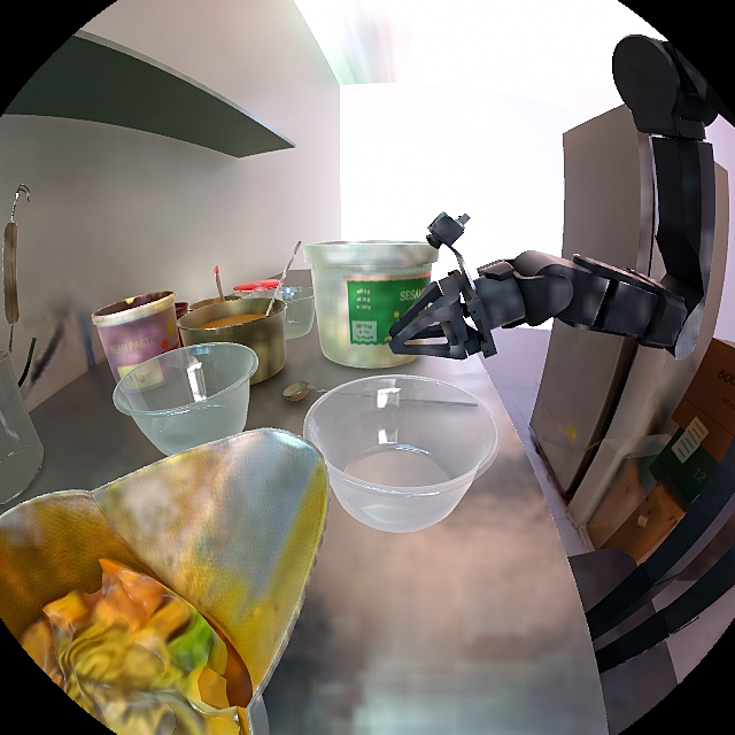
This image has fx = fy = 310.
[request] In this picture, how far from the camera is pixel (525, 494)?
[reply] About 0.230 m.
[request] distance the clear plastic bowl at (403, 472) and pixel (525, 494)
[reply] About 0.114 m, straight-line.
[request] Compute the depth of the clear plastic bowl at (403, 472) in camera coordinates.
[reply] About 0.266 m from the camera.
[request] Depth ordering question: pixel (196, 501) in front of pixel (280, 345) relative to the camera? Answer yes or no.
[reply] yes
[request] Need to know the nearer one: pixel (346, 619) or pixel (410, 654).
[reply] Pixel (410, 654) is nearer the lens.
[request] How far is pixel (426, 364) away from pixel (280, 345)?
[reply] Close to 0.228 m.
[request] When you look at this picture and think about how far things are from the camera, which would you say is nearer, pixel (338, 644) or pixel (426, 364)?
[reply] The closer one is pixel (338, 644).
